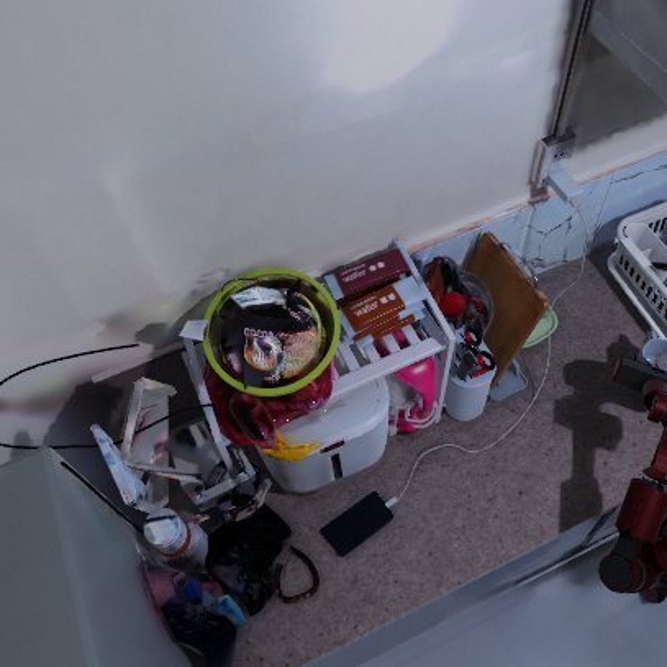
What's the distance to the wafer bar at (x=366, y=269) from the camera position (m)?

1.38 meters

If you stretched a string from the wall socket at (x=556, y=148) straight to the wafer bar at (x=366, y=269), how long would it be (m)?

0.45 meters

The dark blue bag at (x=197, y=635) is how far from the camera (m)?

1.28 meters

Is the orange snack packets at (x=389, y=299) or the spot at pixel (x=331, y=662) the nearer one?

the orange snack packets at (x=389, y=299)

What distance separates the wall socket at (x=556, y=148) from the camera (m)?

1.38 meters

